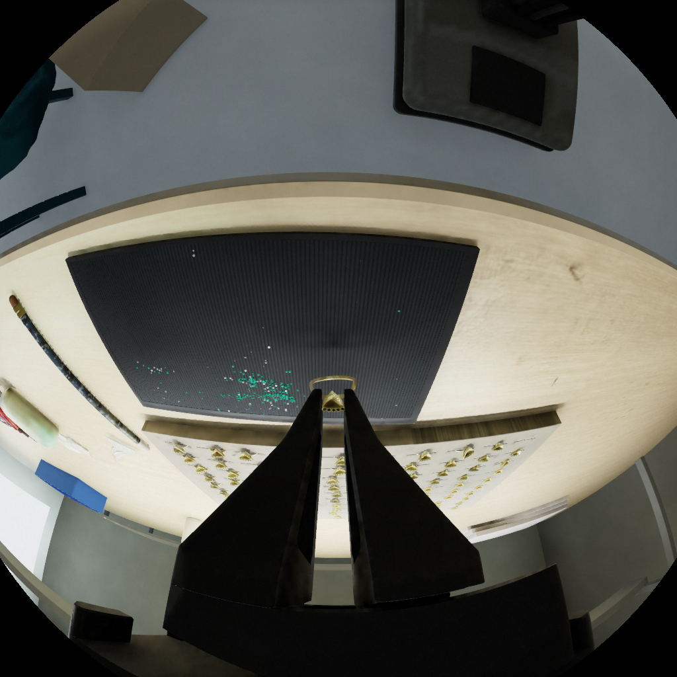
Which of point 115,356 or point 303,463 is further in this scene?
point 115,356

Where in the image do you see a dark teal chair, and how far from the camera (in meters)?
(71, 194), 0.551 meters

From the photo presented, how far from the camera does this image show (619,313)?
0.340 feet

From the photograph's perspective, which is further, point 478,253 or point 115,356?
point 115,356

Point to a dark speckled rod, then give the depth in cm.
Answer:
[63, 368], 12.8 cm

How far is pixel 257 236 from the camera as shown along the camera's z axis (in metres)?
0.08

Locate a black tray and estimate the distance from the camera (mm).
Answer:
[362,330], 109 mm

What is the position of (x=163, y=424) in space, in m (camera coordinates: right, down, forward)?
(-0.124, 0.061, 0.164)

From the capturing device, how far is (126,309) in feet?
0.33

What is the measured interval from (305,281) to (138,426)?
0.19 m

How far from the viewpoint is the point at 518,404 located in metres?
0.15

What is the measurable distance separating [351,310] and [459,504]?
0.29m

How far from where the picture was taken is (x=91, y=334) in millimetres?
113

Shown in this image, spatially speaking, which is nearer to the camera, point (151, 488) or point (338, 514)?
point (338, 514)

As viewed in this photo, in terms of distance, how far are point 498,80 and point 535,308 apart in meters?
0.64

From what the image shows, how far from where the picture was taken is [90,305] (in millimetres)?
98

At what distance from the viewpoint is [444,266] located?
91 mm

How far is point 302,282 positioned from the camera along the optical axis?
95mm

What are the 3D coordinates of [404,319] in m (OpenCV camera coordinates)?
(0.026, -0.007, 0.106)

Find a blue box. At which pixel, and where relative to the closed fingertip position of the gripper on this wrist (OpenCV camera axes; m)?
(72, 482), offset (-0.666, 0.337, 0.291)

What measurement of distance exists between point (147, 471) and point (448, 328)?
35.3 centimetres

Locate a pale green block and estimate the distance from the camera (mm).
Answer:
[34, 420], 177 mm
